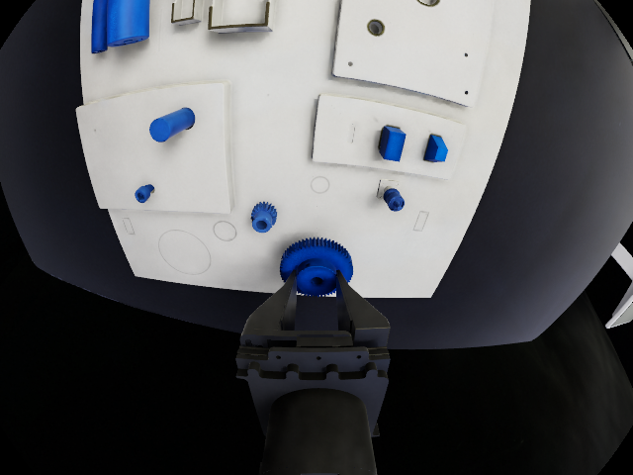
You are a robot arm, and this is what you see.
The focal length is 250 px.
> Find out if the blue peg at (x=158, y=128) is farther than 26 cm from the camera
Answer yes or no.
no
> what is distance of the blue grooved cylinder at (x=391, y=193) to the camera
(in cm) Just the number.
19.0
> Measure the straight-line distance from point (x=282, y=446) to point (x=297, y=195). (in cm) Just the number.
17.8
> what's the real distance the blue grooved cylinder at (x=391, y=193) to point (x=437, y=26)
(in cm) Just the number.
13.5
